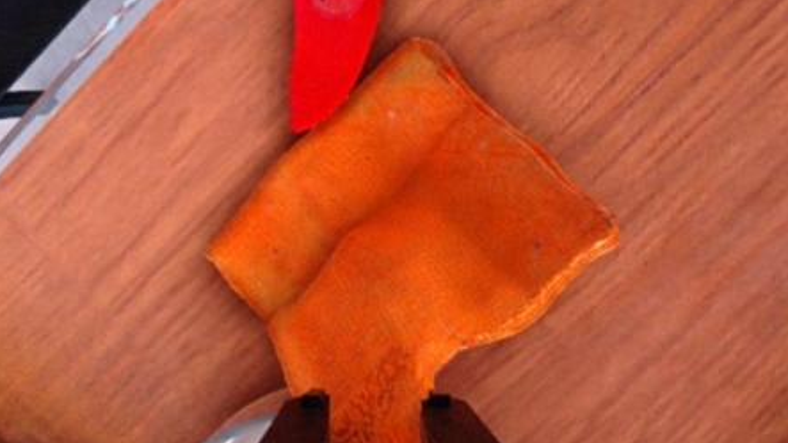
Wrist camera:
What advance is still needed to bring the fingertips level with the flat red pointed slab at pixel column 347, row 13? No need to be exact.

0.06 m

